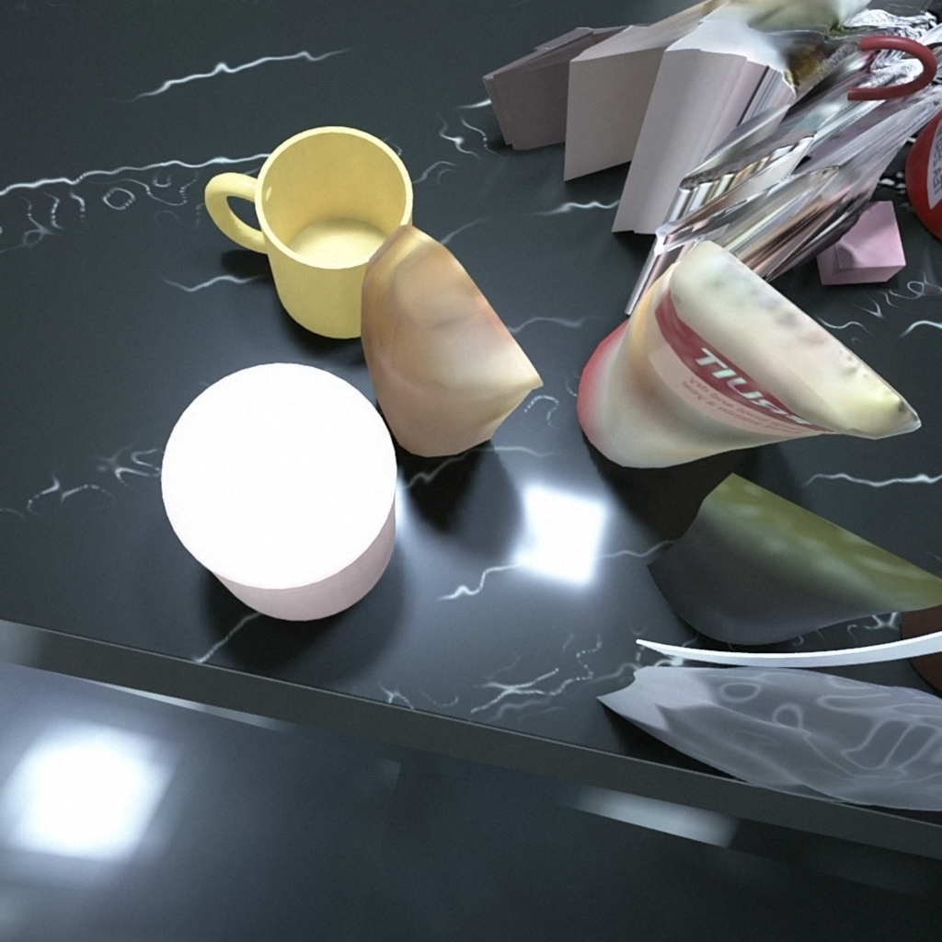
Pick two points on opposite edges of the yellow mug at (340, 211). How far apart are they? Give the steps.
Actual size: about 9.5 cm
Edges: (271, 269), (401, 162)
Size in the image = sqrt((401 - 271)^2 + (269 - 162)^2) = 168 px
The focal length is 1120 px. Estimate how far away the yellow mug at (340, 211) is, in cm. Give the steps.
Depth = focal length * actual size / size in the image = 1120 * 9.5 / 168 = 63.3 cm
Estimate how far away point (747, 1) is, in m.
0.568
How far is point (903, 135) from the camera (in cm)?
61.1
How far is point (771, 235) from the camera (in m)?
0.608
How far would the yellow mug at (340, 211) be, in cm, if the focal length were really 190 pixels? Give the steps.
Depth = focal length * actual size / size in the image = 190 * 9.5 / 168 = 10.7 cm
